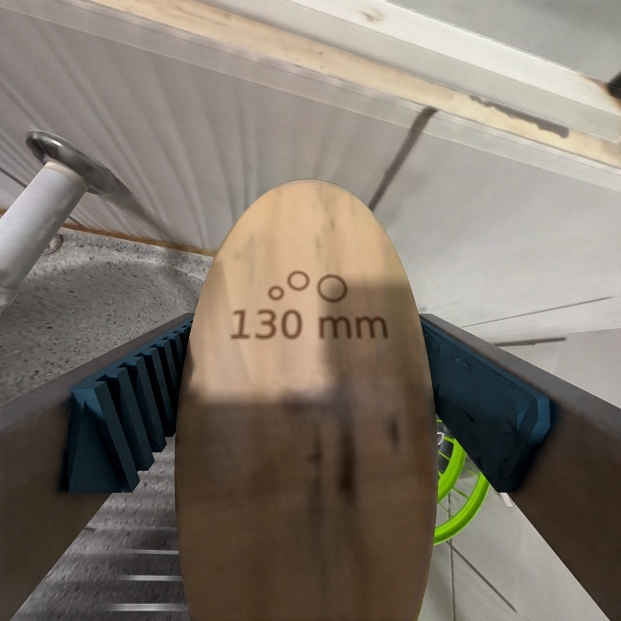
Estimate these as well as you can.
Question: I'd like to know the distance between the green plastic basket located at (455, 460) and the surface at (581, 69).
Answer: 718 millimeters

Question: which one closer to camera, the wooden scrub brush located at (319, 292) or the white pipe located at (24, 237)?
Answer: the wooden scrub brush

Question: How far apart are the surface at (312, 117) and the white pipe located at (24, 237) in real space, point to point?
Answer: 213 millimeters

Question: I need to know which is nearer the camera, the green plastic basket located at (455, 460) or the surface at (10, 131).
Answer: the surface at (10, 131)

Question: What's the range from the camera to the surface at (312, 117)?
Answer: 115 millimeters

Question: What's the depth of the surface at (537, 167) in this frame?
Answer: 124 millimeters

